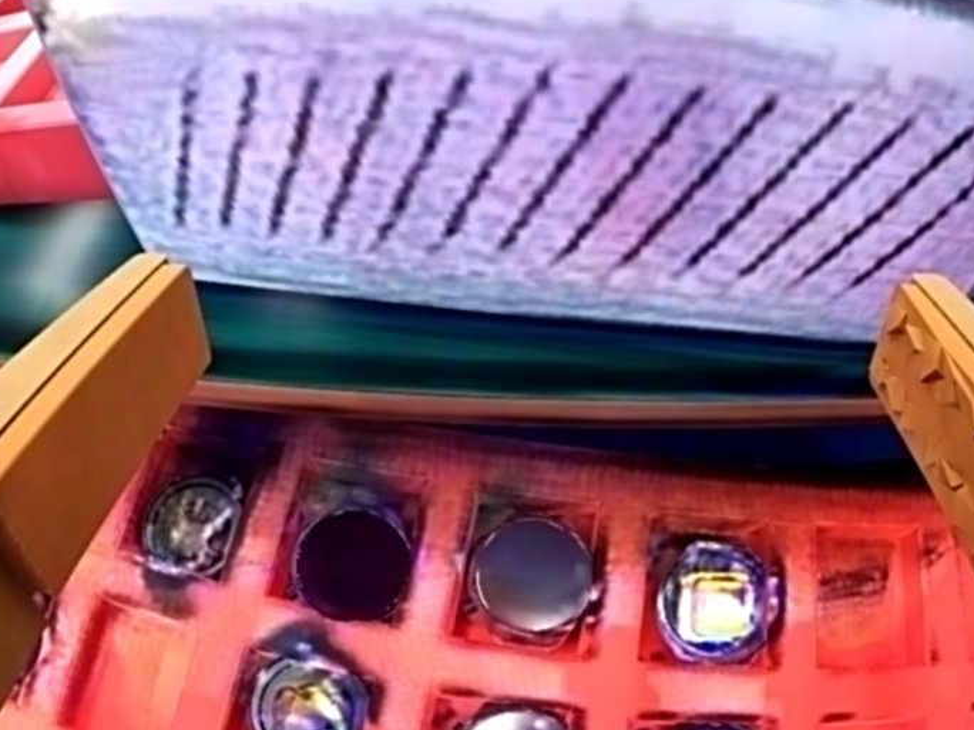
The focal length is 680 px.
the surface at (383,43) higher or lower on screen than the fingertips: Higher.
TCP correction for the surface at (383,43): Left by 30 mm; up by 18 mm.
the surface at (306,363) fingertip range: 119 mm.
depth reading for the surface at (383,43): 120 mm.
